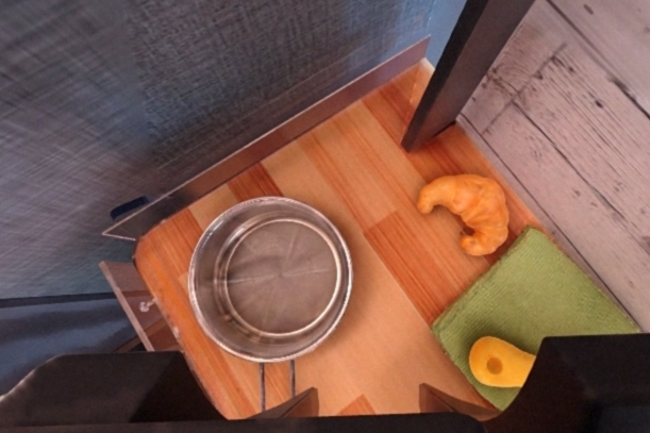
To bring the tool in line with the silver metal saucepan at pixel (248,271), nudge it left.
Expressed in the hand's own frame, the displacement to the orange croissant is 7 cm right, 4 cm up and 10 cm forward.
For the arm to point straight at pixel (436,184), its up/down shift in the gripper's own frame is 5 cm up.
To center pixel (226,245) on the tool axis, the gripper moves 9 cm left and 2 cm up.
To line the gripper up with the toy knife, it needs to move 9 cm right.
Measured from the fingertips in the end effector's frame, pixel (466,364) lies 6 cm right, 5 cm down and 6 cm forward.
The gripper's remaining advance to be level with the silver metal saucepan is 10 cm.
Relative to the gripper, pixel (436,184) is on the right.
